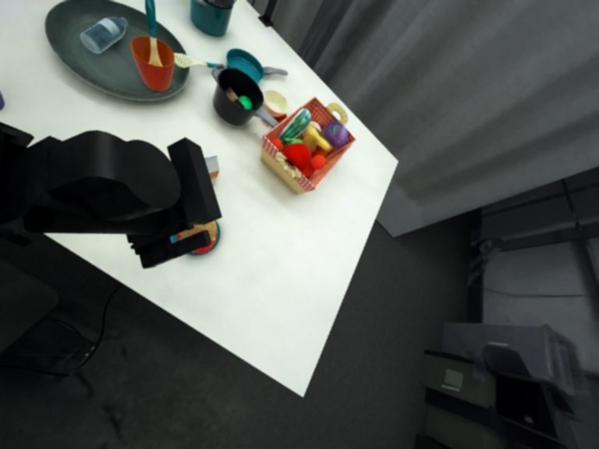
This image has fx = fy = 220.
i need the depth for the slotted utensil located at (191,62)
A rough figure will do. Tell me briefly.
It's roughly 55 cm from the lens.
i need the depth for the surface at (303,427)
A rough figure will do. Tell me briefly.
It's roughly 118 cm from the lens.
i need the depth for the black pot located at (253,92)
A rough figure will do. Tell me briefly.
It's roughly 60 cm from the lens.
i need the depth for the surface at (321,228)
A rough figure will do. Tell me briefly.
It's roughly 65 cm from the lens.
